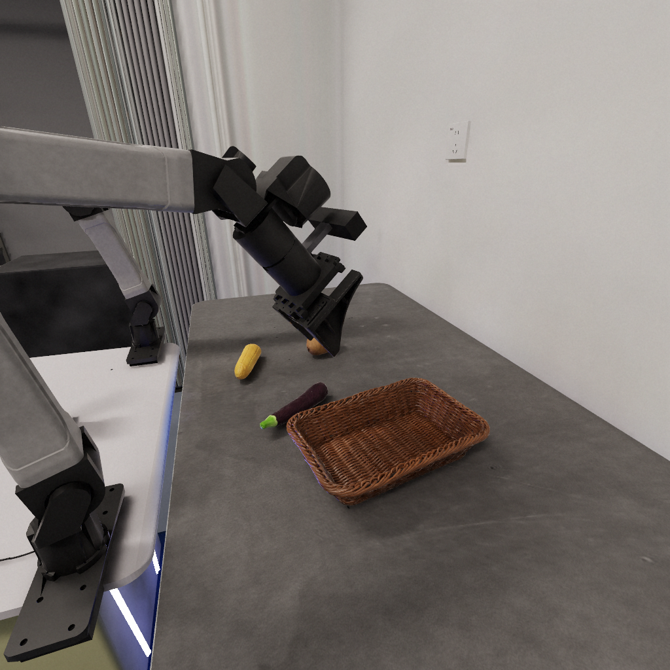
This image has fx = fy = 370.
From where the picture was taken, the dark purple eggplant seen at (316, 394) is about 71.8 centimetres away.
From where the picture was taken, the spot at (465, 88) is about 92.2 centimetres away.
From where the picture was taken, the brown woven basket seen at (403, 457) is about 58.5 centimetres away.
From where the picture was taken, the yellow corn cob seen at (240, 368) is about 81.4 centimetres away.
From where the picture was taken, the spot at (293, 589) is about 41.8 centimetres away.
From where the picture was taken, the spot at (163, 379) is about 83.8 centimetres away.
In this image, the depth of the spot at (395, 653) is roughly 36.2 centimetres.
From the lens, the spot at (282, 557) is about 45.3 centimetres away.
